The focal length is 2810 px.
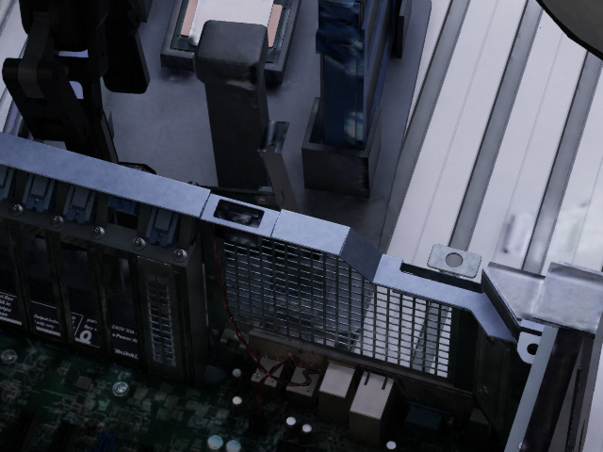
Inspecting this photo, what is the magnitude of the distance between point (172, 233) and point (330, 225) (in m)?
0.078

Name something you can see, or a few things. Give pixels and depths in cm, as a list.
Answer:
- open computer case (491, 397): 130.9 cm

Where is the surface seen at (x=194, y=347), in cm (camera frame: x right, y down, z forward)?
(-5.2, 5.9, 136.6)

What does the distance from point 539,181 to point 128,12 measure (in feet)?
0.847

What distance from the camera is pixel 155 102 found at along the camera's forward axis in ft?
4.933

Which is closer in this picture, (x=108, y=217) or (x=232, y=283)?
(x=108, y=217)

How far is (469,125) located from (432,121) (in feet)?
0.065

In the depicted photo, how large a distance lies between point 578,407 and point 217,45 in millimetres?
248

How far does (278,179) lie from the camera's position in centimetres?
136.4

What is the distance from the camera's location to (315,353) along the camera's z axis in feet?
4.469

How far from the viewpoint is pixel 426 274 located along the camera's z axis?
127.6 cm

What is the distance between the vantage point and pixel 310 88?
1.508 metres

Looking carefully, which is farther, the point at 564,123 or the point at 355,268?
the point at 564,123

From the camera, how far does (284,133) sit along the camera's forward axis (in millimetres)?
1332

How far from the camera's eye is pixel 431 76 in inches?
60.06

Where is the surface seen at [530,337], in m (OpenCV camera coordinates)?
(0.101, 0.049, 1.234)

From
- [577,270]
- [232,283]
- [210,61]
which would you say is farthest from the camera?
[232,283]

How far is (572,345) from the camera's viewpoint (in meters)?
1.228
